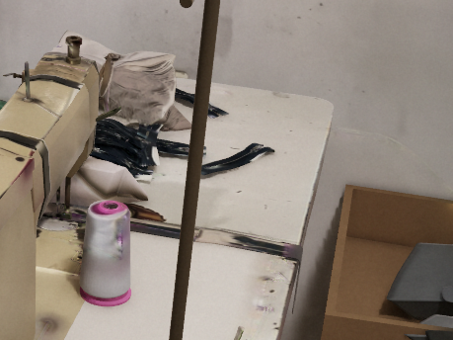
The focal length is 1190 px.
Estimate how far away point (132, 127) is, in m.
1.82
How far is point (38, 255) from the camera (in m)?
1.49
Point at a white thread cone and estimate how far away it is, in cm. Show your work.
Location: (97, 285)
Edge pixels: (105, 199), (105, 306)
Size in the image = 306 - 199 = 107 px
Actual size ≈ 12.6 cm
Distance from the camera = focal length × actual size / size in the image = 1190 × 12.6 / 107 = 140.1 cm
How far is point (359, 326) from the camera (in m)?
1.79
